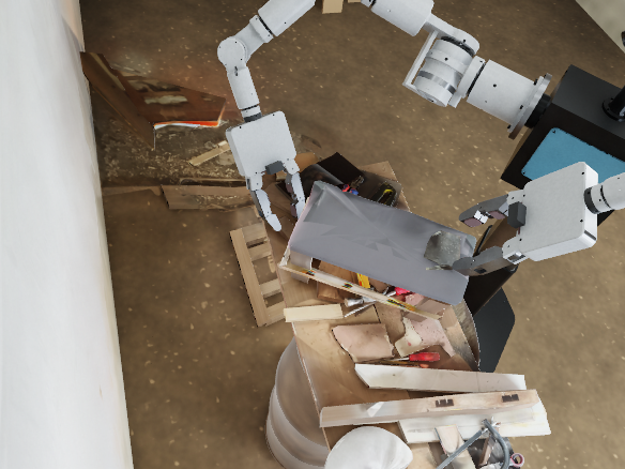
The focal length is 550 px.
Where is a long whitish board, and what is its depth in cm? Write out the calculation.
Location: (507, 381)
Opposite edges: (357, 375), (525, 385)
Apparent size = √((525 - 357)² + (385 - 375)²) = 168 px
Actual size ≈ 43.9 cm
Depth = focal length × actual size / apparent size = 550 × 43.9 / 168 = 143.7 cm
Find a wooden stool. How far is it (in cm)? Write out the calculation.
Location: (344, 230)
Opposite edges: (295, 225), (466, 285)
Apparent size = √((466 - 295)² + (285 - 225)²) = 181 px
Actual size ≈ 39.3 cm
Depth = focal length × actual size / apparent size = 550 × 39.3 / 181 = 119.4 cm
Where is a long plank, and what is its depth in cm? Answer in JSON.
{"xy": [209, 199], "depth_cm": 261.9}
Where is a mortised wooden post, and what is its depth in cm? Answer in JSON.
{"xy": [405, 411], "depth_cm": 123.2}
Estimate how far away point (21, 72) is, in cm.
130.5
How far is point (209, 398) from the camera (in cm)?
218.7
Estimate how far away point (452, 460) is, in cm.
123.6
